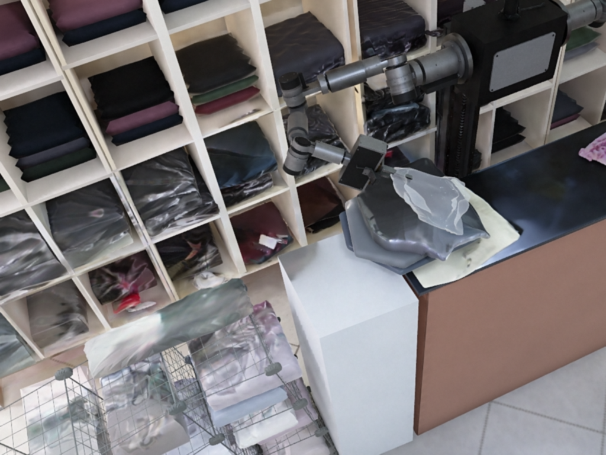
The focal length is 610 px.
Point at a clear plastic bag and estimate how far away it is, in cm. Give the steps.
Location: (434, 202)
Endpoints: (397, 193), (468, 208)
Apparent span = √((468 − 397)² + (208 − 193)²) = 73 px
Physical span ≈ 19.0 cm
Distance from the camera = focal length × physical span / apparent span = 610 × 19.0 / 73 = 158.8 cm
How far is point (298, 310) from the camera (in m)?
1.83
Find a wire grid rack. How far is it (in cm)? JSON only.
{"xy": [59, 374], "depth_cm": 174.6}
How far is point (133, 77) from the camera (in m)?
2.19
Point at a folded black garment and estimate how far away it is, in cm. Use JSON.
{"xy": [224, 83], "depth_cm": 217.9}
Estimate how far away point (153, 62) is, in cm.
226.3
